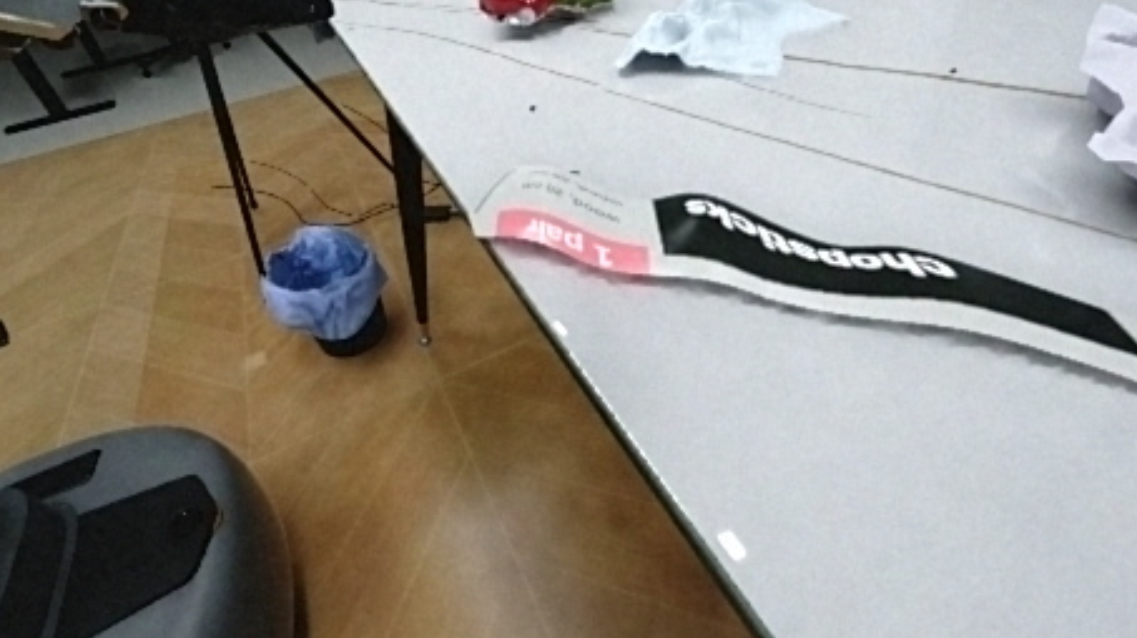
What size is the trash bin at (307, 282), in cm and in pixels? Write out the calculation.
True size ≈ 29.5 cm
Opposite edges: (325, 226), (325, 354)
Apparent size = 354 - 226 = 128 px
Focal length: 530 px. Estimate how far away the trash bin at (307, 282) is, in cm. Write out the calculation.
Distance = focal length * true size / apparent size = 530 * 29.5 / 128 = 122.1 cm
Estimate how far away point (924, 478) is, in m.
0.113
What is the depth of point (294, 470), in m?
1.002
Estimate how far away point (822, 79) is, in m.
0.280
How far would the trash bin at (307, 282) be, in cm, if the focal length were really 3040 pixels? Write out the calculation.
Distance = focal length * true size / apparent size = 3040 * 29.5 / 128 = 700.6 cm
